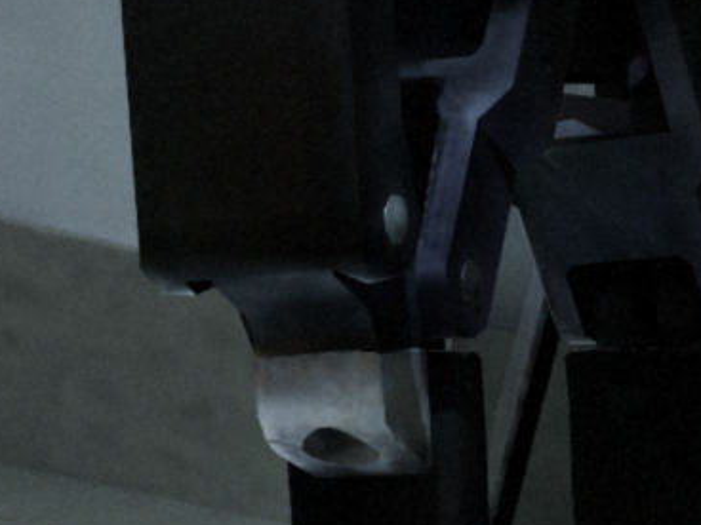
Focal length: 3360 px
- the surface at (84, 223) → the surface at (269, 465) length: 13 centimetres
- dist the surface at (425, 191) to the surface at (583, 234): 7 centimetres
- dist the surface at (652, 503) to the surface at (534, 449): 77 centimetres
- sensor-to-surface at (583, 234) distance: 44 centimetres
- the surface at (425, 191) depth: 38 centimetres
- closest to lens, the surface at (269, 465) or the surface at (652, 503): the surface at (652, 503)
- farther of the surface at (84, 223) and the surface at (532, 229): the surface at (84, 223)
